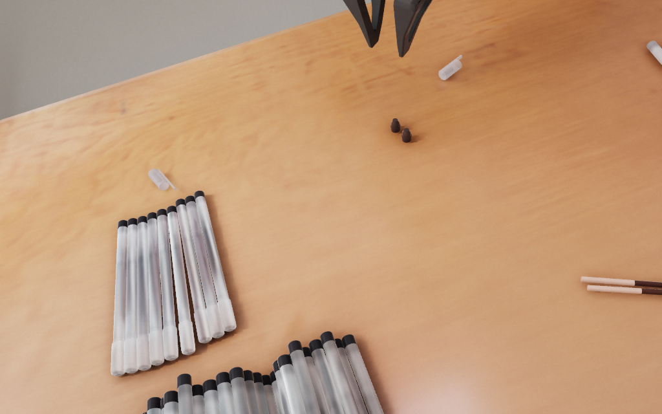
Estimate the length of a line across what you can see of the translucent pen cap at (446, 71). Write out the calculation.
Real span: about 2.6 cm
Edge pixels: (439, 77), (460, 61)
Span in the image = sqrt((460 - 439)^2 + (77 - 61)^2) = 26 px
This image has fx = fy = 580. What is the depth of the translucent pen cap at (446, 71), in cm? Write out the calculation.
Distance = focal length * real span / span in the image = 580 * 2.6 / 26 = 58.0 cm
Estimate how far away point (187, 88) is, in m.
0.636
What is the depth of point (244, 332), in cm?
43.4
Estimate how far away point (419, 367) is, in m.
0.397
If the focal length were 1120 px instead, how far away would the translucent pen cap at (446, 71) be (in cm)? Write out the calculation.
Distance = focal length * real span / span in the image = 1120 * 2.6 / 26 = 112.0 cm
